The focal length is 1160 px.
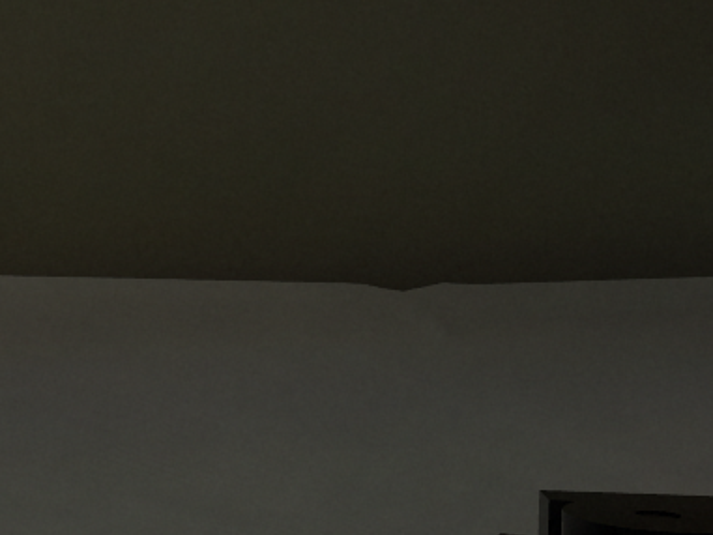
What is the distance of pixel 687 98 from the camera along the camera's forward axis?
114.9 centimetres

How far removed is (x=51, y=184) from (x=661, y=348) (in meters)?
0.654

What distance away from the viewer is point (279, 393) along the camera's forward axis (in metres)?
1.068

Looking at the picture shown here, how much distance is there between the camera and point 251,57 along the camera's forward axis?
974mm

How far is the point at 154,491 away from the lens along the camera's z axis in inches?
41.24

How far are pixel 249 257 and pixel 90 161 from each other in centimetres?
16.3

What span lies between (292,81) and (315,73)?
2.1cm

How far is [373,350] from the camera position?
3.583 ft

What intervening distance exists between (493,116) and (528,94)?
4.1 cm

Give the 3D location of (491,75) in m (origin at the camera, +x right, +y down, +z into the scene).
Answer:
(0.124, -0.176, 1.062)

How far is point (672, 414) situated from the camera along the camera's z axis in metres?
1.252

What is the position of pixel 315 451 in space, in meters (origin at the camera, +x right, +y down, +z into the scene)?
(-0.039, 0.175, 1.099)

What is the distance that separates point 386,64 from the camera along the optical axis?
1.020 m

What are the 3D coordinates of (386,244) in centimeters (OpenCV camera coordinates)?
(2.8, -2.2, 106.9)

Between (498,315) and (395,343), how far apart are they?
0.111 metres

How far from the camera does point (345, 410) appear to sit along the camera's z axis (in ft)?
3.604

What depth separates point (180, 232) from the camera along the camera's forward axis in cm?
99.3

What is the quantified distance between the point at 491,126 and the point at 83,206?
1.245ft
